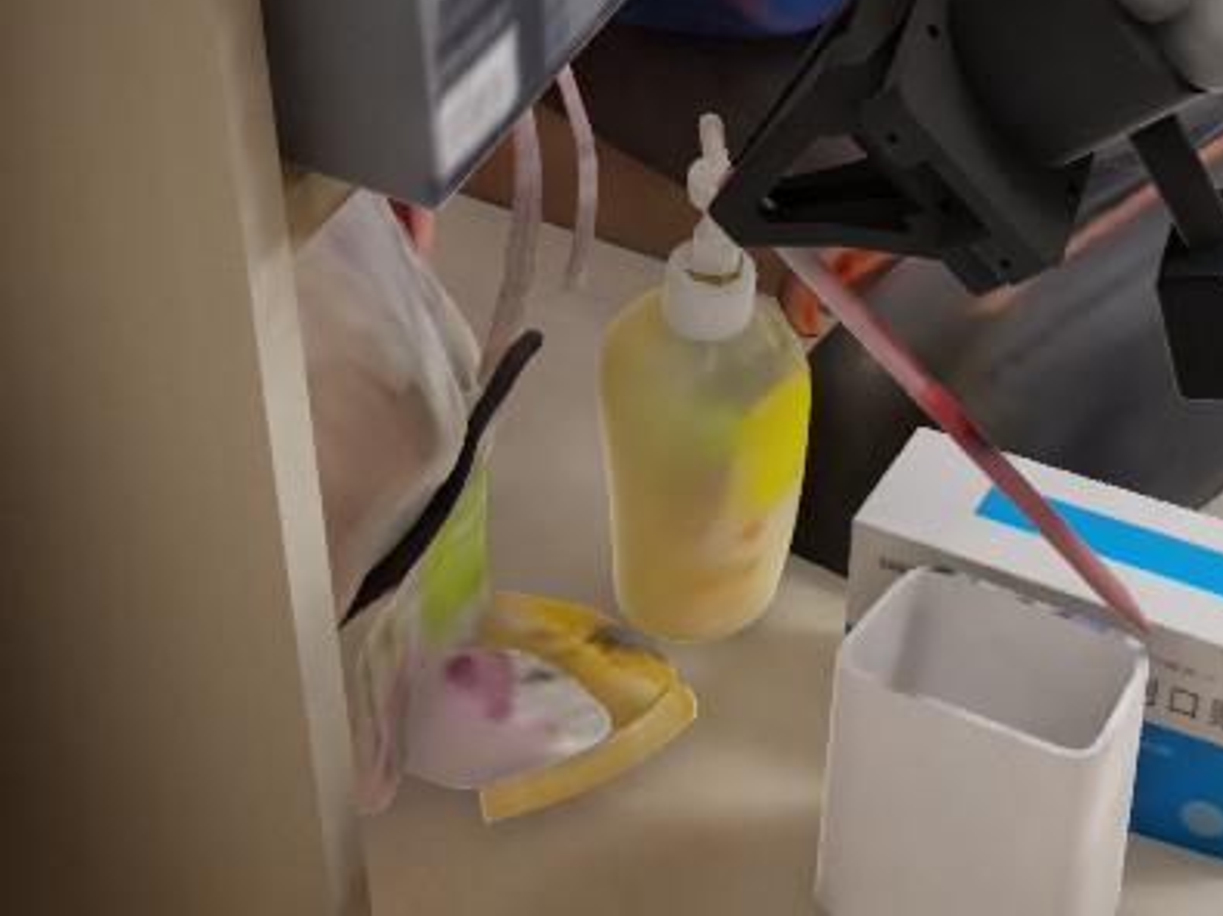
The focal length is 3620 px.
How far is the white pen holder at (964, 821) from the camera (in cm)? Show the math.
Physical size ≈ 9.1 cm
Edge pixels: (830, 735), (1136, 763)
Apparent size = √((1136 - 830)² + (763 - 735)²) = 307 px
Distance from the camera = focal length · physical size / apparent size = 3620 · 9.1 / 307 = 107.3 cm
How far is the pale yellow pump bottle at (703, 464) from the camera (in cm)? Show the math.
Physical size ≈ 6.7 cm
Edge pixels: (606, 464), (804, 464)
Apparent size = 804 - 606 = 198 px
Distance from the camera = focal length · physical size / apparent size = 3620 · 6.7 / 198 = 122.5 cm
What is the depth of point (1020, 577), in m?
1.10
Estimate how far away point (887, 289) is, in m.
1.22
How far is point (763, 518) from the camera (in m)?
1.19
